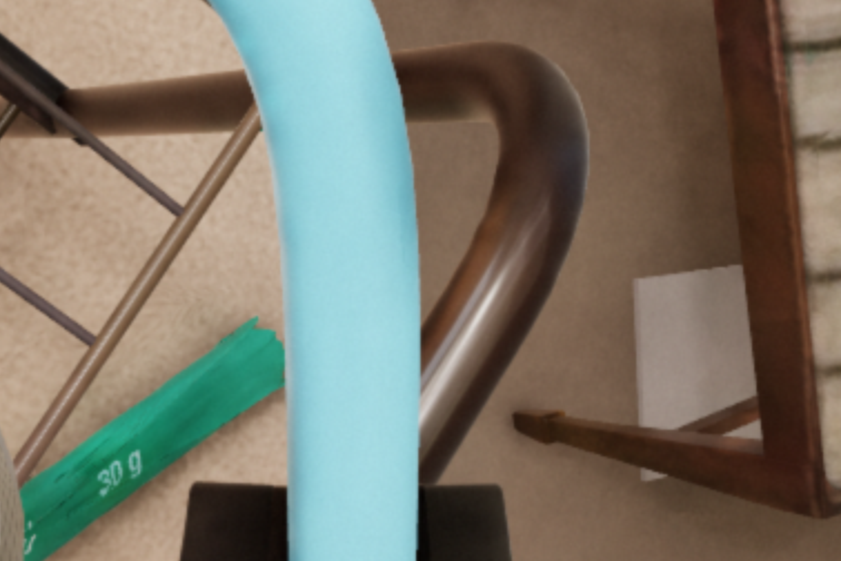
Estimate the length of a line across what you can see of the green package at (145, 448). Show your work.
Real size ≈ 2.7 cm
Edge pixels: (120, 414), (161, 471)
Size in pixels = √((161 - 120)² + (471 - 414)²) = 70 px
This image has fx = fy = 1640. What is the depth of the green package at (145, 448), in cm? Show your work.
Distance = focal length · real size / size in pixels = 1640 · 2.7 / 70 = 63.3 cm
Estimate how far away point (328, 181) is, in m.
0.07
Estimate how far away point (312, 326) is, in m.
0.07
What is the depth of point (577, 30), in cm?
168.8
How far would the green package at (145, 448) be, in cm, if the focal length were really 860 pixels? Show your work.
Distance = focal length · real size / size in pixels = 860 · 2.7 / 70 = 33.2 cm
